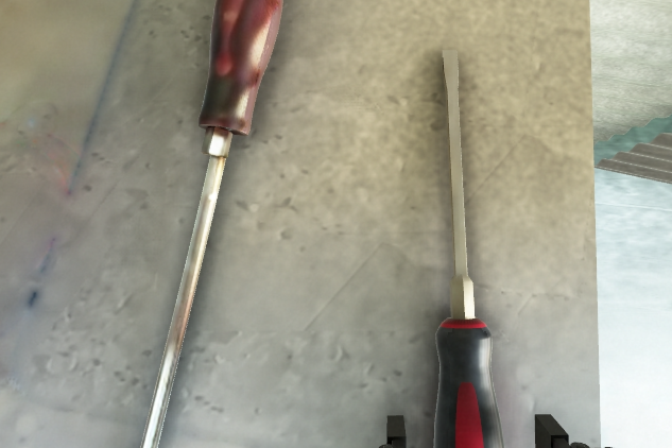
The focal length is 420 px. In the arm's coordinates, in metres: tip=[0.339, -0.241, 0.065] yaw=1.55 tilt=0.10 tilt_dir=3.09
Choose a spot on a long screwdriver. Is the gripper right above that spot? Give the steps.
Long screwdriver: at (231, 37)
Spot straight below the gripper: (459, 416)
Offset right in the image ≈ -0.109 m
Offset up in the image ≈ 0.175 m
Image right, in the arm's axes = (cos(yaw), sin(yaw)) = (cos(1.55), sin(1.55)) = (0.021, 1.000)
Image up, in the arm's axes = (-sin(yaw), cos(yaw)) = (-1.000, 0.021)
Move = offset right · image right + offset up · image up = -0.109 · (0.021, 1.000) + 0.175 · (-1.000, 0.021) = (-0.177, -0.105) m
Target = tip + move = (0.339, -0.241) + (-0.177, -0.105) = (0.162, -0.346) m
Length of the move = √((-0.177)² + (-0.105)²) = 0.206 m
Lined up (within 0.02 m)? 0.206 ≥ 0.02, so no
